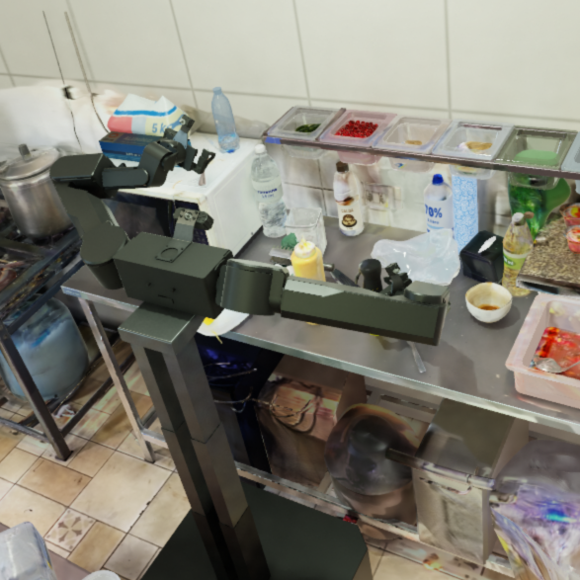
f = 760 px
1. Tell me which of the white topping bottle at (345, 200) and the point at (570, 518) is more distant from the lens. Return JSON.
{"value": "white topping bottle at (345, 200)"}
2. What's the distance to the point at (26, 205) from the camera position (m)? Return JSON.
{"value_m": 2.88}
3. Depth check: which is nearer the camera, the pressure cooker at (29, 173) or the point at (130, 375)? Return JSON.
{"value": "pressure cooker at (29, 173)"}
